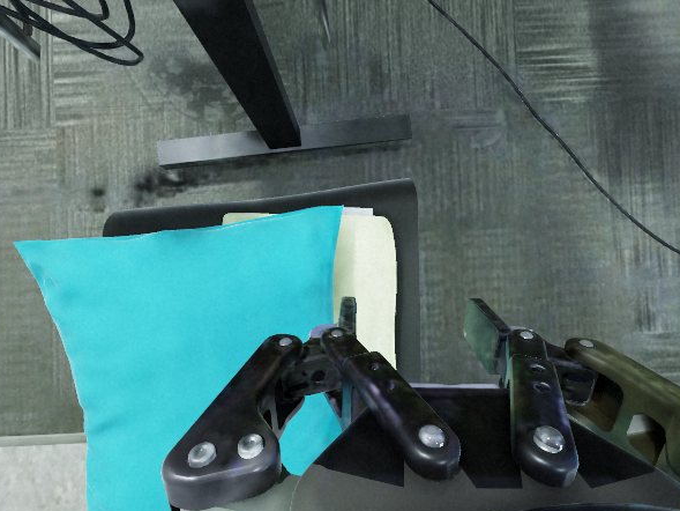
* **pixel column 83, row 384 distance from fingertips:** 11.8 inches
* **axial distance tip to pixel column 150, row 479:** 1.9 inches
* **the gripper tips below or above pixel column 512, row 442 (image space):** above
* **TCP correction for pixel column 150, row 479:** left 8.2 inches, then down 7.3 inches
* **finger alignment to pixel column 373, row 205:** left 0.2 inches, then up 1.1 inches
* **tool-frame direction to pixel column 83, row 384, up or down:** down
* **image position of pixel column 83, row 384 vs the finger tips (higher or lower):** lower
